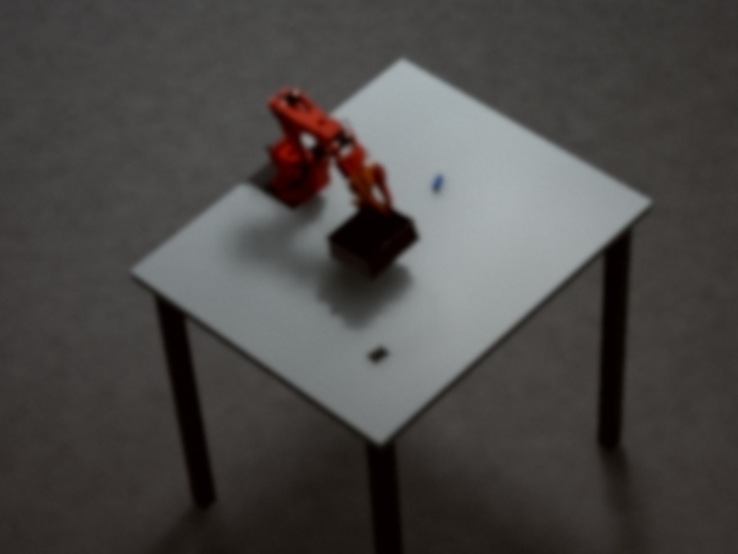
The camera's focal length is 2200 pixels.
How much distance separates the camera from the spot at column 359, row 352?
4.05 metres.
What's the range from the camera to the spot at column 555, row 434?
4.84 metres.
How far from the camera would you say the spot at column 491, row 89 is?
5.60 metres.
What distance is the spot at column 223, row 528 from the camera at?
4.71 metres.
